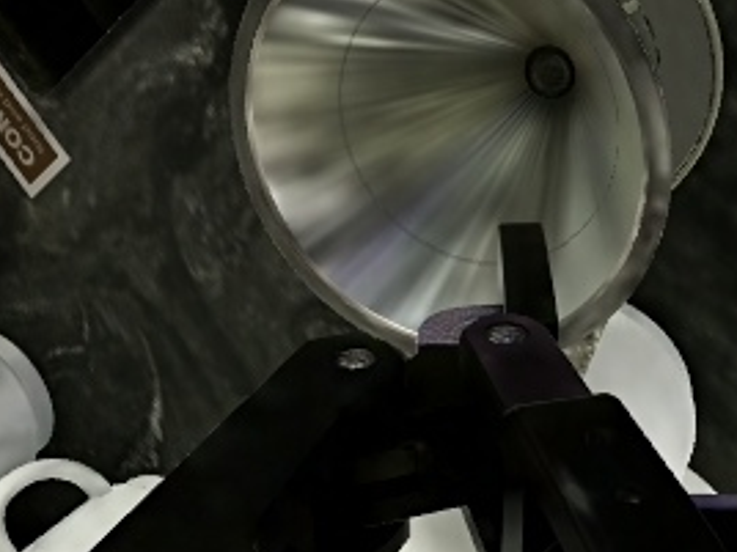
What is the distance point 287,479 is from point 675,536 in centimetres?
3.9

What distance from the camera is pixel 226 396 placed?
0.420m

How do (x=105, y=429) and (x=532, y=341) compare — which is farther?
(x=105, y=429)

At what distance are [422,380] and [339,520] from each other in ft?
0.066

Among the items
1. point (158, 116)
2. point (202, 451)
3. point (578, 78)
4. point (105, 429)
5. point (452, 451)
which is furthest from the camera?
point (105, 429)

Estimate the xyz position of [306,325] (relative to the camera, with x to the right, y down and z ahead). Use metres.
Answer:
(-0.023, 0.018, 0.382)

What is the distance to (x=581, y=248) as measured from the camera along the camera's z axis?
238 millimetres

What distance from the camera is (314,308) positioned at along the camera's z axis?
0.377m

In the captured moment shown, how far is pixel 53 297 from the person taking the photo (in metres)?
0.449

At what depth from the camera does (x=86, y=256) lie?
0.428 meters

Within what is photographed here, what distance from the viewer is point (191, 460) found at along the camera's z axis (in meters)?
0.105

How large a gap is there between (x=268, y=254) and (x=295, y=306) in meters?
0.022

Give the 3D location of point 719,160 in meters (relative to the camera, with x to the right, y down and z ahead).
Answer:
(0.099, -0.033, 0.277)

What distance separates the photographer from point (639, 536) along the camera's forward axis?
8.4 cm

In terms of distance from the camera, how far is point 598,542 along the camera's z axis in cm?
8.4

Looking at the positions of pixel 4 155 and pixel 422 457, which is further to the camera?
pixel 4 155
